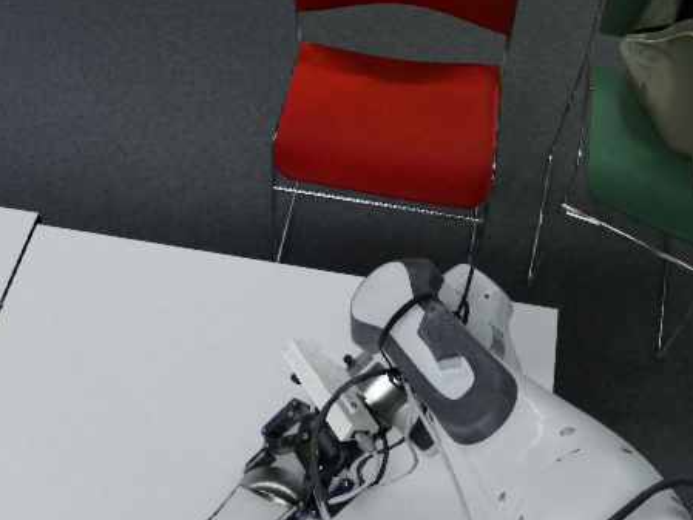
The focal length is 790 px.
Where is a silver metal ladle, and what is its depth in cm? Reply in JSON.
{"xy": [275, 489], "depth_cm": 82.4}
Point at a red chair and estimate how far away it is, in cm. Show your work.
Location: (426, 121)
Opposite edges: (289, 80), (501, 98)
Apparent size = √((501 − 289)² + (98 − 80)²) = 213 px
Real size ≈ 44.6 cm
Distance from the camera = focal length × real size ÷ apparent size = 790 × 44.6 ÷ 213 = 165.4 cm
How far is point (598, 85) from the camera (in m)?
1.532
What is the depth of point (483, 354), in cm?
54.5
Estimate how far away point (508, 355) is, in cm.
69.5
